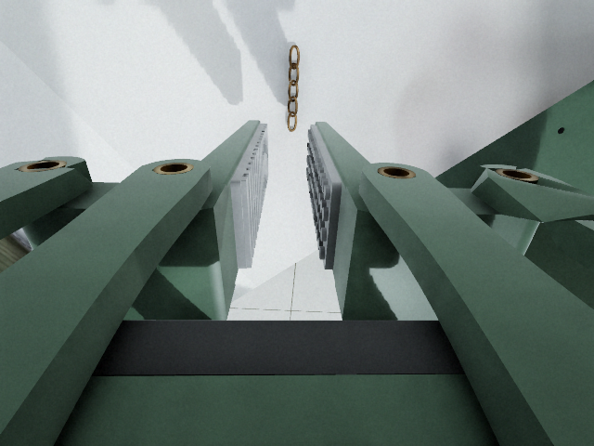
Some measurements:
1. depth of the short brown link chain at (296, 66)
In millimeters, please.
140 mm.
2. depth of the point at (564, 232)
In millimeters, please.
34 mm.
3. depth of the point at (7, 376)
In millimeters, please.
15 mm.
4. depth of the point at (314, 167)
In millimeters, please.
88 mm.
5. depth of the point at (472, 164)
In millimeters, please.
575 mm.
6. depth of the point at (568, 284)
In millimeters, please.
376 mm.
7. Find the depth of the point at (99, 242). In millimeters, please.
27 mm.
8. So how far is the point at (226, 143) from the short brown link chain at (296, 66)? In millimeters, please.
83 mm.
